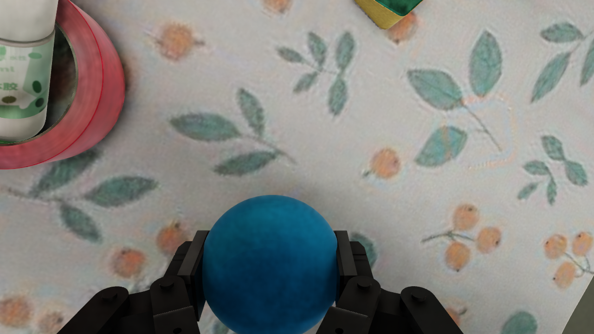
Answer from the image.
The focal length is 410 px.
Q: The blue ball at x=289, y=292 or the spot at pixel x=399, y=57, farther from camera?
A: The spot at pixel x=399, y=57
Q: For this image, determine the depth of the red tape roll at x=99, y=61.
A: 21.3 cm
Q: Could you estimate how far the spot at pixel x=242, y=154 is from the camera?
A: 27.5 cm
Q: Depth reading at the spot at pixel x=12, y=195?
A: 25.3 cm
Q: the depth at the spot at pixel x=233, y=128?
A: 27.2 cm
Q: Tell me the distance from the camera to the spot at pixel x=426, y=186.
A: 30.0 cm
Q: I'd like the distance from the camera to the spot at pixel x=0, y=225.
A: 25.4 cm
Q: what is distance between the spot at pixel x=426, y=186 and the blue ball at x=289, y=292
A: 17.9 cm
